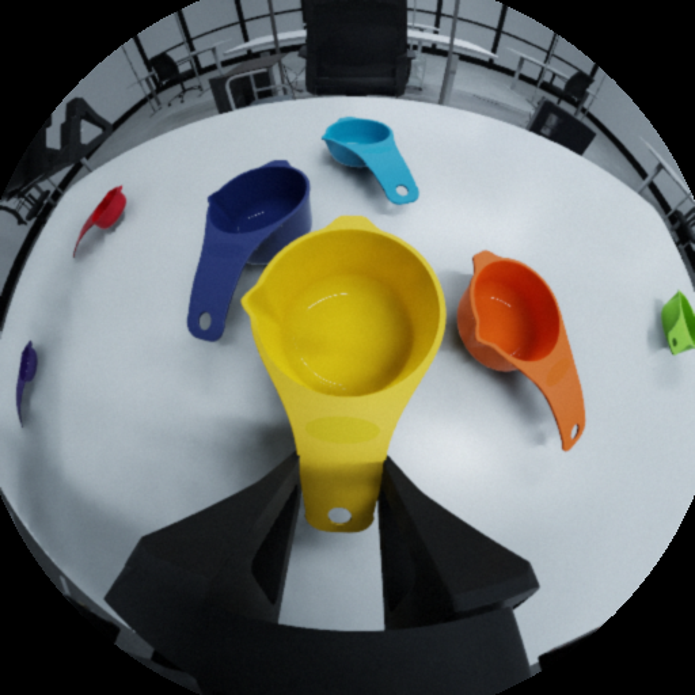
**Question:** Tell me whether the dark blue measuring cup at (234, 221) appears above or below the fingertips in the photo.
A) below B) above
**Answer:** B

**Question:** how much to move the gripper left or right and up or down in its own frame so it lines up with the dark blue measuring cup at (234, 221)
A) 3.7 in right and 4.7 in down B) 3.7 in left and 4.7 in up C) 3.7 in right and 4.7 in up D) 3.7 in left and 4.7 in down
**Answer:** B

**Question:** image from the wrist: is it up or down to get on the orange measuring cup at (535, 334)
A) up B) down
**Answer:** A

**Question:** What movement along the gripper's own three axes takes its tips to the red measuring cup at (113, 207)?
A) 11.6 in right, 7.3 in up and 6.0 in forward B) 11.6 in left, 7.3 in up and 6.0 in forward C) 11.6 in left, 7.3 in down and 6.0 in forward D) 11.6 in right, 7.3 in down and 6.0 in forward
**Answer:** B

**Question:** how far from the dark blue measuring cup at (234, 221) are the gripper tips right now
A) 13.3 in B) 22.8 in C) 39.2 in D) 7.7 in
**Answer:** D

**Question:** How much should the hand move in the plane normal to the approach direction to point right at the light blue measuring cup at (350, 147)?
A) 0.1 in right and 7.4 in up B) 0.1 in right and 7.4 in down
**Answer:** A

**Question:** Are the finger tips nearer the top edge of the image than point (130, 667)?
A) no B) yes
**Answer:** B

